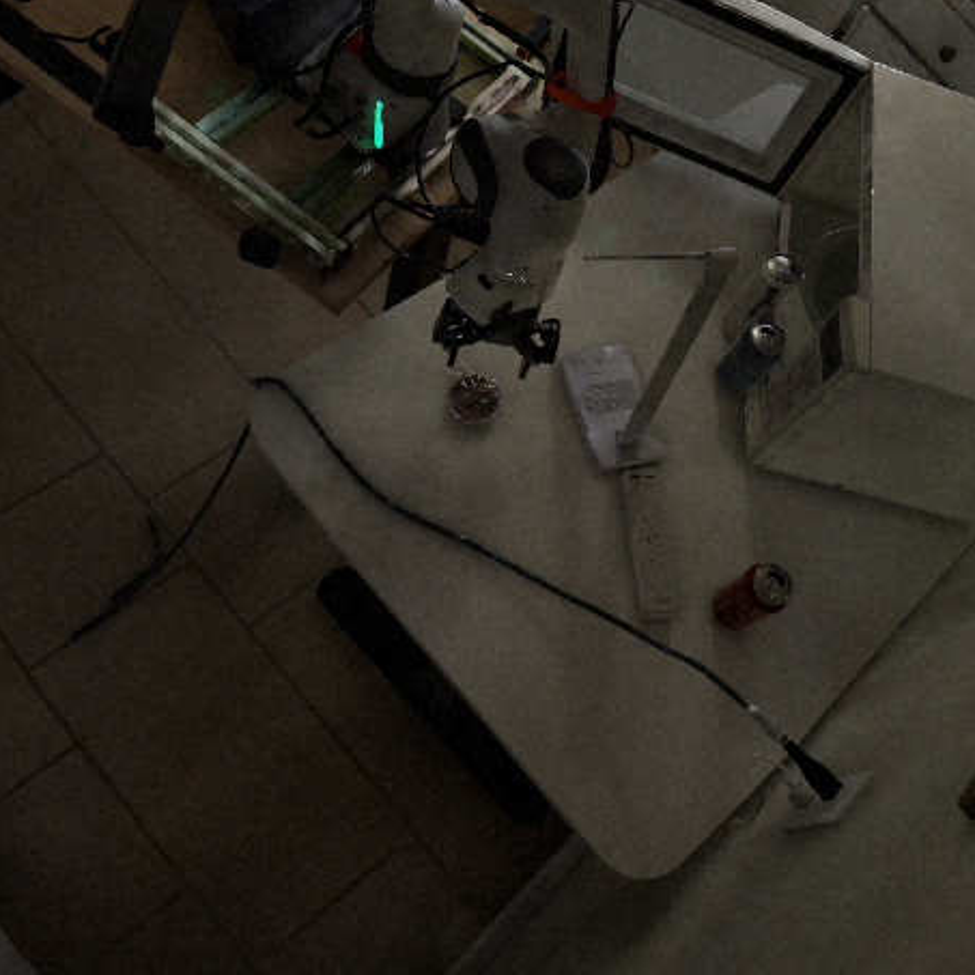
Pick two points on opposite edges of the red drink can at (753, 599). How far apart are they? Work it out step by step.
Actual size ≈ 6.5 cm
Edge pixels: (740, 574), (765, 619)
Size in the image = √((765 − 740)² + (619 − 574)²) = 51 px
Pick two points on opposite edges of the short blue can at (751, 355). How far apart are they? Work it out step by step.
Actual size ≈ 12.5 cm
Edge pixels: (723, 387), (779, 326)
Size in the image = √((779 − 723)² + (387 − 326)²) = 83 px
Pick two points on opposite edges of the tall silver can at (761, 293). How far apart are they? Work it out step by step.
Actual size ≈ 15.2 cm
Edge pixels: (729, 331), (792, 258)
Size in the image = √((792 − 729)² + (331 − 258)²) = 96 px
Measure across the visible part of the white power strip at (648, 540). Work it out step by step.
Actual size ≈ 20.4 cm
Edge pixels: (638, 469), (659, 617)
Size in the image = √((659 − 638)² + (617 − 469)²) = 149 px
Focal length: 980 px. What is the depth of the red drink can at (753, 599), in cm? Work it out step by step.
Distance from the camera = focal length × actual size / size in the image = 980 × 6.5 / 51 = 124.9 cm
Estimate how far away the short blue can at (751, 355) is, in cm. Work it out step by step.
Distance from the camera = focal length × actual size / size in the image = 980 × 12.5 / 83 = 147.6 cm
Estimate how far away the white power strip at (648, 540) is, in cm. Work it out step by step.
Distance from the camera = focal length × actual size / size in the image = 980 × 20.4 / 149 = 134.2 cm
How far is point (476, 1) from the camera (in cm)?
267.6
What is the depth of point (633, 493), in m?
1.317
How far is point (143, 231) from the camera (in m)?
2.107
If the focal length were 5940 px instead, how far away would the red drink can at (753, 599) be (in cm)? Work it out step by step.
Distance from the camera = focal length × actual size / size in the image = 5940 × 6.5 / 51 = 757.1 cm
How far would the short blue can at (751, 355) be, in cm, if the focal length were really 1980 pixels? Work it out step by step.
Distance from the camera = focal length × actual size / size in the image = 1980 × 12.5 / 83 = 298.2 cm
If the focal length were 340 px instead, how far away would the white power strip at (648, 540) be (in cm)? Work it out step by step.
Distance from the camera = focal length × actual size / size in the image = 340 × 20.4 / 149 = 46.6 cm
